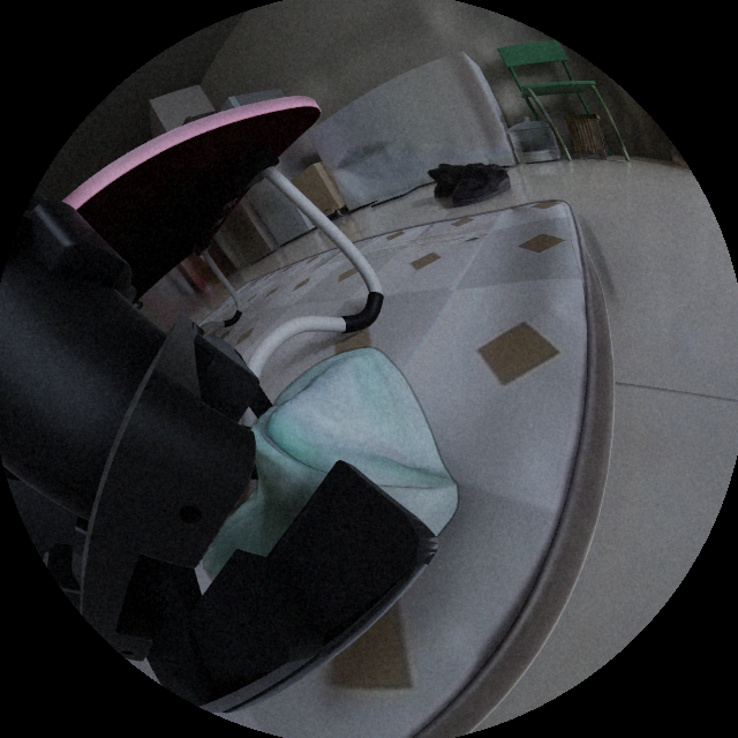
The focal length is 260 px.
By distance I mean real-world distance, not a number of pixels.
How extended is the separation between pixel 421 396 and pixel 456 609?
0.419 ft

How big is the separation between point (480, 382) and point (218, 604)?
15.9cm

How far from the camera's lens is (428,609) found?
0.07 m

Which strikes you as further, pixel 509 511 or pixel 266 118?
pixel 266 118

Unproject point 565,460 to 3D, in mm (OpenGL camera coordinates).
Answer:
(89, -42, -90)

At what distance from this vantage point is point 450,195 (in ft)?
2.38

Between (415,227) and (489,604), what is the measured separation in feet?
2.10

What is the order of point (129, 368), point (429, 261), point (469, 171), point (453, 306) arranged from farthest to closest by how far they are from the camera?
point (469, 171) > point (429, 261) > point (453, 306) > point (129, 368)

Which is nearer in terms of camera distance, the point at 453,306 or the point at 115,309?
the point at 115,309

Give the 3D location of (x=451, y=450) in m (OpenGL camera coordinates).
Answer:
(0.043, -0.043, -0.128)

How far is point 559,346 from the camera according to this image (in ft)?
0.44

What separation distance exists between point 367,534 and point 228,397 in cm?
4.8

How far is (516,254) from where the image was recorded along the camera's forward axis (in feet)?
0.79

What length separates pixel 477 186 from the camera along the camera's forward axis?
53.2 cm

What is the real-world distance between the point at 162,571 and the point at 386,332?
0.25 metres

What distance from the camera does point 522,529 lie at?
8.0 cm

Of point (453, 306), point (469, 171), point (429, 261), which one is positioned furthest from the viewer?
point (469, 171)

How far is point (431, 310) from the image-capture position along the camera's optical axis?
245mm

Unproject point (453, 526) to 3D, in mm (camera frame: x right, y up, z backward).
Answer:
(38, -70, -97)

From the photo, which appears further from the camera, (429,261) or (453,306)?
(429,261)

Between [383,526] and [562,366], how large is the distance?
0.486ft

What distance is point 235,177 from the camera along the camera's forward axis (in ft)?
0.76

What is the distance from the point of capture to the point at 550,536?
0.234ft
